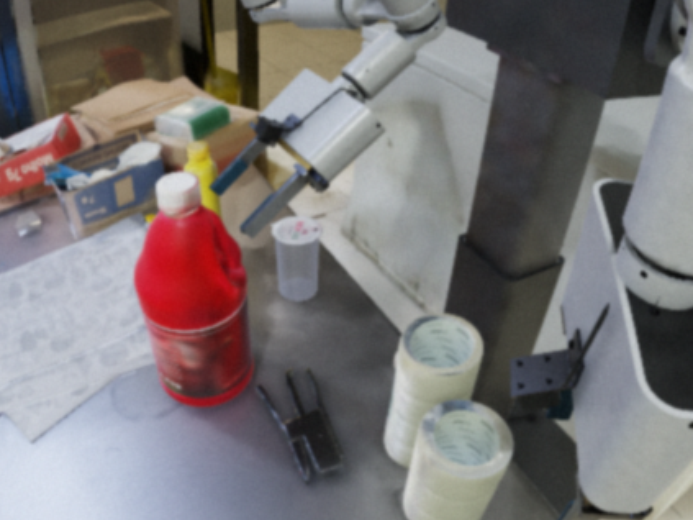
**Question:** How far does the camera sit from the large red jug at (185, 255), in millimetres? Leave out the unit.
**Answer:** 602

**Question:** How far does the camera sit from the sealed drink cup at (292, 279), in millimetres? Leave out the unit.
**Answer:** 886

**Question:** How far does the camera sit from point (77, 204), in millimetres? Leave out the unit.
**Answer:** 1004

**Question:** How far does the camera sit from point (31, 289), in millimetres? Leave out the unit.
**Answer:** 916

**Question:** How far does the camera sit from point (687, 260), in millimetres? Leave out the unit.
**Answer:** 208

